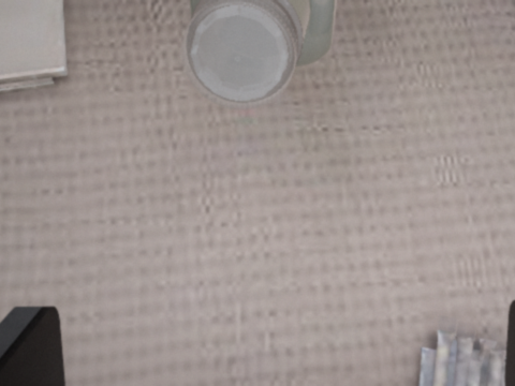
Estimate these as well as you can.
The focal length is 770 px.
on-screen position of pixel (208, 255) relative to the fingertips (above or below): Above.
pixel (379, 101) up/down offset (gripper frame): Up 4mm.
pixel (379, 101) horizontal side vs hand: Right.
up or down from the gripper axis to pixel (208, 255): Down.
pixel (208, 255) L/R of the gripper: Left.
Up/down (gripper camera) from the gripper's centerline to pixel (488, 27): Up.
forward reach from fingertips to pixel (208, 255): 285mm.
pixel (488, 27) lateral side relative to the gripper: Right.
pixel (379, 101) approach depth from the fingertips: 352mm.
